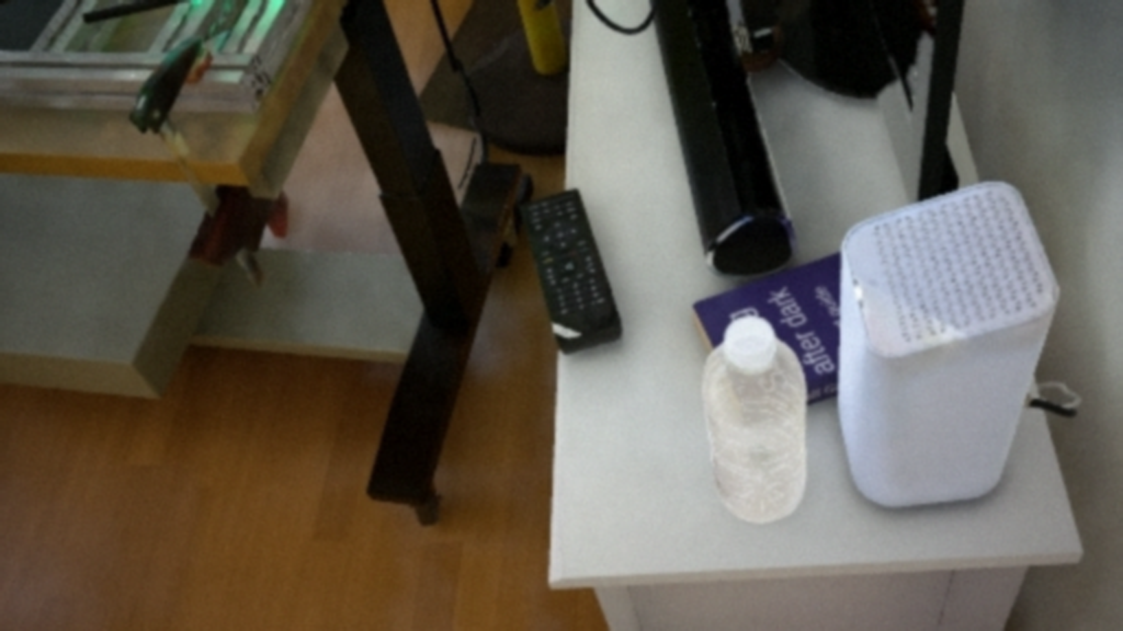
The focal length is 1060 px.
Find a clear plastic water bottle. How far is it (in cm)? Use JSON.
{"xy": [749, 474], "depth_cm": 68.7}
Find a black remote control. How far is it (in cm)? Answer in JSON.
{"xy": [584, 277], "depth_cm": 88.0}
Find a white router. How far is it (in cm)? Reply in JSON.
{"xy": [904, 347], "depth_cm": 59.6}
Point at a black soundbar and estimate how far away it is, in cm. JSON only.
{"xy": [722, 182], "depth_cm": 84.9}
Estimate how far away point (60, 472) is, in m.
1.69
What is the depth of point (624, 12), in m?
1.12
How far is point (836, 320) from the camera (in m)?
0.81
